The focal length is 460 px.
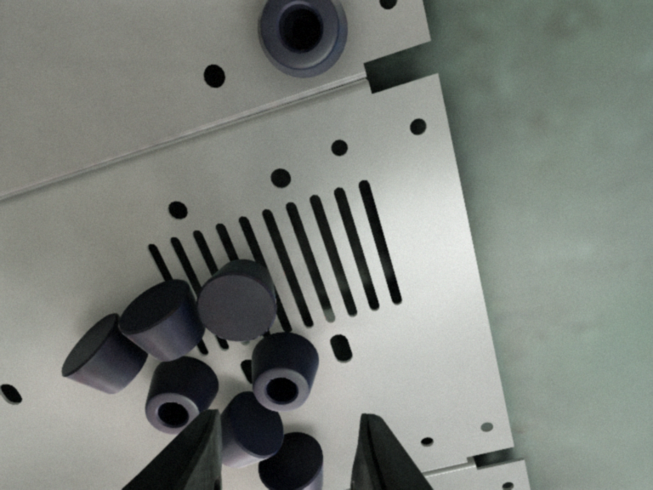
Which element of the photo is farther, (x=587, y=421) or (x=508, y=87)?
(x=587, y=421)

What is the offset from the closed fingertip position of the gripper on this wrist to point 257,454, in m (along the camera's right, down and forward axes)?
(-0.009, 0.014, 0.024)

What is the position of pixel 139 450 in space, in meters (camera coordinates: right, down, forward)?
(-0.056, 0.062, 0.139)

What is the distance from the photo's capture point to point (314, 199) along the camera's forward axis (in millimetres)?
118

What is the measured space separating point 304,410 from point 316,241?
53 mm

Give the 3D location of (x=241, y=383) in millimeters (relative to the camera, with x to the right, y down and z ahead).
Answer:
(-24, 39, 129)

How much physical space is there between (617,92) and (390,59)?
54 millimetres

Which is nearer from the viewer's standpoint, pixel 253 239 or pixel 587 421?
pixel 253 239

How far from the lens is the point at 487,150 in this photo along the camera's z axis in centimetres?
11.3

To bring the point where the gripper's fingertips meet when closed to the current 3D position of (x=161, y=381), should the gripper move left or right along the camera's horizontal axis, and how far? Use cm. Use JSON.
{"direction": "left", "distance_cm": 3.4}

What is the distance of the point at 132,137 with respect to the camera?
4.06 inches

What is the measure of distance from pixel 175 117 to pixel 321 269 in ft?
0.160

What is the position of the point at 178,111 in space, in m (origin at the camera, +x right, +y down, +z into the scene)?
(-0.032, -0.029, 0.101)

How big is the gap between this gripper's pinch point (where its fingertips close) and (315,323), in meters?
0.035

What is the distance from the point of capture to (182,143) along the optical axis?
0.341ft

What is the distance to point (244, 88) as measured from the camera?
0.099 metres

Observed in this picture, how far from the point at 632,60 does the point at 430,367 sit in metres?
0.089

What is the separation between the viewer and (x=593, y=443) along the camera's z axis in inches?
5.91

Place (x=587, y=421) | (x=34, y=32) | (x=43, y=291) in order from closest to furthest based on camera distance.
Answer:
1. (x=34, y=32)
2. (x=43, y=291)
3. (x=587, y=421)

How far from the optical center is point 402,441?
0.452ft

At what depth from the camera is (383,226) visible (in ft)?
0.365

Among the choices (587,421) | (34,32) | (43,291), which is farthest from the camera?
(587,421)

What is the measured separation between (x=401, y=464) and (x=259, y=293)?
47 millimetres

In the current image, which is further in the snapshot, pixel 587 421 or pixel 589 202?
pixel 587 421

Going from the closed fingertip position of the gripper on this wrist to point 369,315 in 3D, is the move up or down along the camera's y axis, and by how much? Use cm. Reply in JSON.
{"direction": "up", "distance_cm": 2.1}

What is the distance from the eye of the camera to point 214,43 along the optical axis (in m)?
0.096
